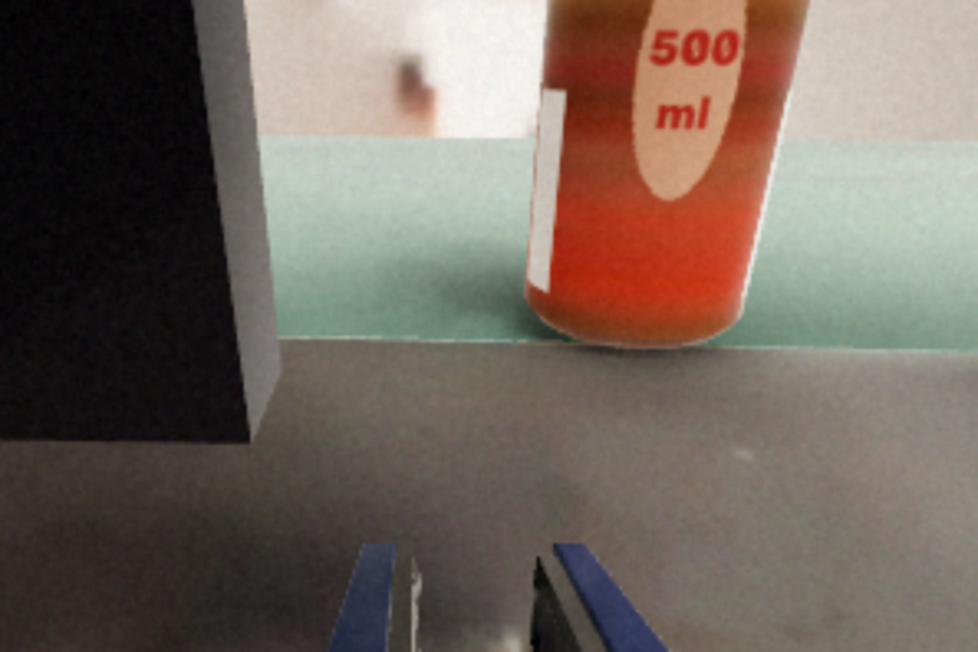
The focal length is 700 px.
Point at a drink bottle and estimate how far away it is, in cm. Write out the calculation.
Pixel: (653, 110)
Edge pixels: (540, 72), (793, 91)
Apparent size = √((793 − 540)² + (91 − 72)²) = 254 px
Physical size ≈ 6.9 cm
Depth = focal length × physical size / apparent size = 700 × 6.9 / 254 = 19.0 cm
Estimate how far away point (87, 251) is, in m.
0.15
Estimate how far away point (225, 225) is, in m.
0.15
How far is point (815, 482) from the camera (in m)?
0.16
